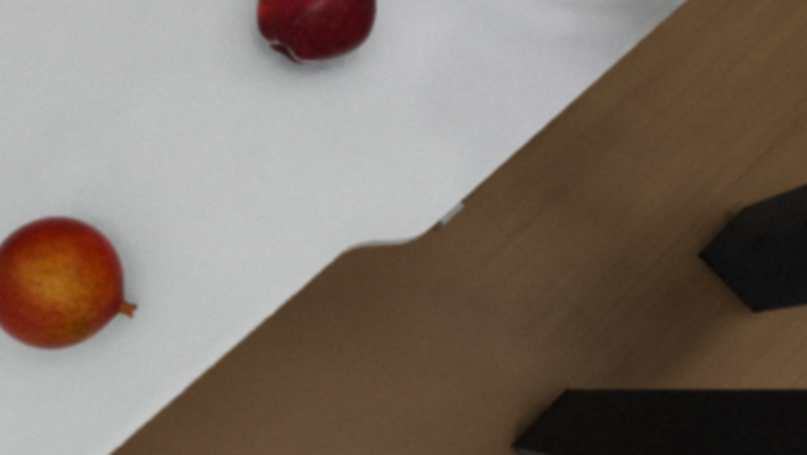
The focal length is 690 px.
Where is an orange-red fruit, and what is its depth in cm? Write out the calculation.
Position in the image: (37, 301)
Edges: (25, 224), (83, 342)
Span in pixels = sqrt((83 - 25)^2 + (342 - 224)^2) = 131 px
Physical span: about 6.9 cm
Distance from the camera = focal length * physical span / span in pixels = 690 * 6.9 / 131 = 36.3 cm
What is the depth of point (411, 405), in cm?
116.6
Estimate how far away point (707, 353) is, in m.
1.228
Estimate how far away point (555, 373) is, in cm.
119.8
